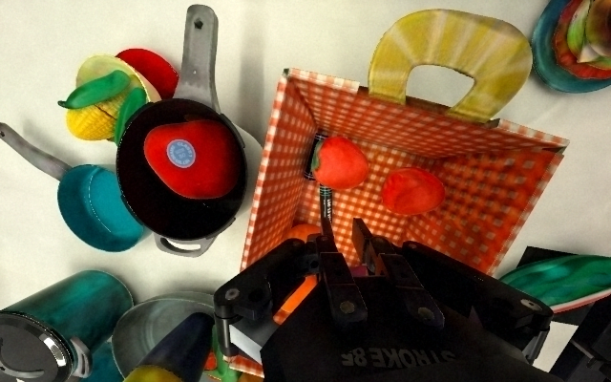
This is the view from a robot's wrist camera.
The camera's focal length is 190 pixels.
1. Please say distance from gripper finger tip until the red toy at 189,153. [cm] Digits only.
14.3
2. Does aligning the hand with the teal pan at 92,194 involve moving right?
No
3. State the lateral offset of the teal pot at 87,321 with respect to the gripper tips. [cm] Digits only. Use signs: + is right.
-30.8
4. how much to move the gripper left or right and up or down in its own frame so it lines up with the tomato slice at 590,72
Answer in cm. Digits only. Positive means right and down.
(21.6, -13.2)
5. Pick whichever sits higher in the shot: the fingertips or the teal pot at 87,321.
The fingertips
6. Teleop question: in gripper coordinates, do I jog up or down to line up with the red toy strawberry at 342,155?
up
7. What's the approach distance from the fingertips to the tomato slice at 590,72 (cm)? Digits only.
3.8
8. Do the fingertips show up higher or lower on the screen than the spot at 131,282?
Higher
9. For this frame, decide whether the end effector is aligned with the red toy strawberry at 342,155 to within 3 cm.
No
